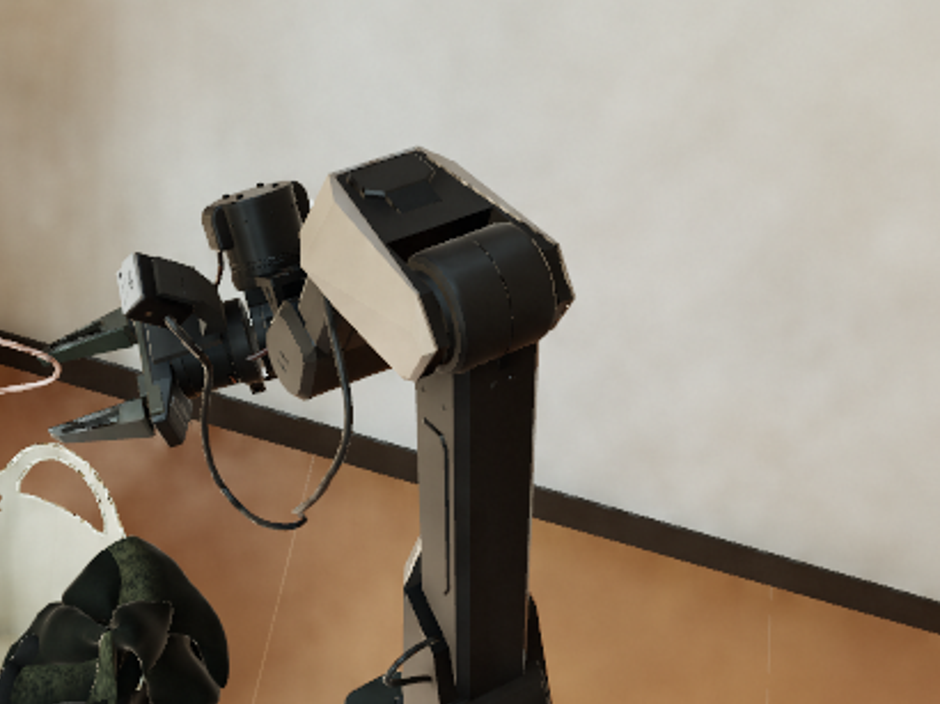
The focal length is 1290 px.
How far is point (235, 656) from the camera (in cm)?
184.8
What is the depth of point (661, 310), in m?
1.589
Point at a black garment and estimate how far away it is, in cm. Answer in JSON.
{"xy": [131, 601], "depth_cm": 144.9}
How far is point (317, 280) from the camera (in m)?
0.699
